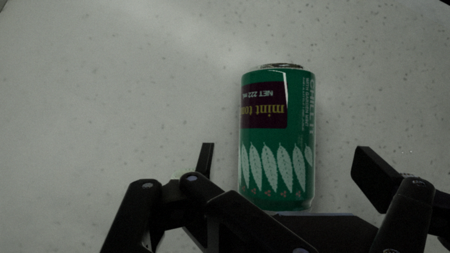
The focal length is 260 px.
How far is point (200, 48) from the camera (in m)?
0.235
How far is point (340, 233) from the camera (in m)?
0.090
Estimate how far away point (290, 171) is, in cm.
17.2
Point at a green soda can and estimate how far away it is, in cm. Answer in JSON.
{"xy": [285, 110], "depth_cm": 17.4}
